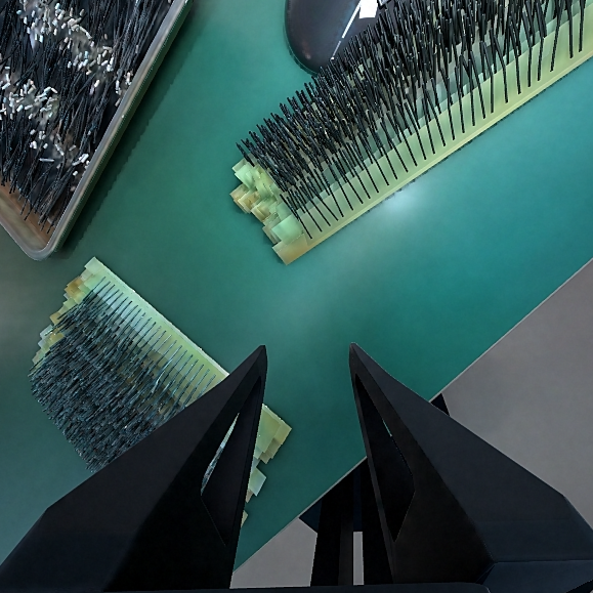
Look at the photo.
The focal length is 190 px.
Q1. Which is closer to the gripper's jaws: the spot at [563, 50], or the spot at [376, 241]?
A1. The spot at [376, 241].

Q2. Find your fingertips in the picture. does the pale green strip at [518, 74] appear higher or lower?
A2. Higher.

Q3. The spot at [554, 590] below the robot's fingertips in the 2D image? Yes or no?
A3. Yes.

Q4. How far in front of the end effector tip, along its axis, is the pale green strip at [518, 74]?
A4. 10.3 centimetres.

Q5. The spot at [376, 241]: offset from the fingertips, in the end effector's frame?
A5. Right: 6.2 centimetres, then up: 4.1 centimetres, then forward: 9.1 centimetres.

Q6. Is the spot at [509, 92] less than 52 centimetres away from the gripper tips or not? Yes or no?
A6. Yes.

